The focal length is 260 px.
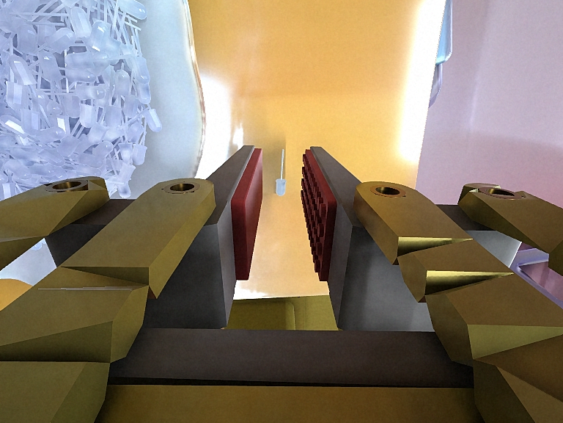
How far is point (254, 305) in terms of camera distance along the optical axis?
0.44m

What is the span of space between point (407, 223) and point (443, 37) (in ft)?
0.99

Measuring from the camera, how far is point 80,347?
18 millimetres

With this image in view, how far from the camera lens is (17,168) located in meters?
0.10

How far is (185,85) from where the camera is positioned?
9.9cm

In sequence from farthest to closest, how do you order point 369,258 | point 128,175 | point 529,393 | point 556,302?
1. point 556,302
2. point 128,175
3. point 369,258
4. point 529,393

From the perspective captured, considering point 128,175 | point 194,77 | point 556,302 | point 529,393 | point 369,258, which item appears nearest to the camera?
point 529,393

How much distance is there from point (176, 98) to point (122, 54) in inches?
0.87

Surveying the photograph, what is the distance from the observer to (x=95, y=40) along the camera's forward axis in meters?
0.09

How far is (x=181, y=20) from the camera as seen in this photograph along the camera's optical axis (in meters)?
0.09

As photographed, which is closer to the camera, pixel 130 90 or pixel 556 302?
pixel 130 90

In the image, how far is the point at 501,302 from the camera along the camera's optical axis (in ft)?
0.07

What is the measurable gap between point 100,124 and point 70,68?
0.02m

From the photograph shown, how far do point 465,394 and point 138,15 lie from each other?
4.93 inches

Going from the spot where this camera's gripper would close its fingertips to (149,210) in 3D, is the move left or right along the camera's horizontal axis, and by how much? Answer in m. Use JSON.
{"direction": "left", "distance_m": 0.019}

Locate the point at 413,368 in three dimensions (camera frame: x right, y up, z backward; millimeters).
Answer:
(11, -13, -22)

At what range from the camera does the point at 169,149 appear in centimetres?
11.4

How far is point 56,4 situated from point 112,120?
0.04 m

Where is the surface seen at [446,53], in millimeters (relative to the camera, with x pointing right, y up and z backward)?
(160, 153, -251)

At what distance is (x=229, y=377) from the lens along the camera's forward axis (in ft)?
0.07

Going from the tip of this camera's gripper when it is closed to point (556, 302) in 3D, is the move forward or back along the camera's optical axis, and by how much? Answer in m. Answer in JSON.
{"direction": "forward", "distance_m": 0.452}

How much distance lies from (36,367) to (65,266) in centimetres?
1.1

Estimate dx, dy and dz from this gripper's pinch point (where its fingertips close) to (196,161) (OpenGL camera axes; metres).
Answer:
(-0.036, 0.006, -0.001)

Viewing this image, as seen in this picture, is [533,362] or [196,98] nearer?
[533,362]

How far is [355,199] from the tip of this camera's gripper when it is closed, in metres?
0.06

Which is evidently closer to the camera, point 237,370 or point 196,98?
point 237,370

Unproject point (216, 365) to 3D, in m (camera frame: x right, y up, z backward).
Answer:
(-0.005, -0.013, -0.021)
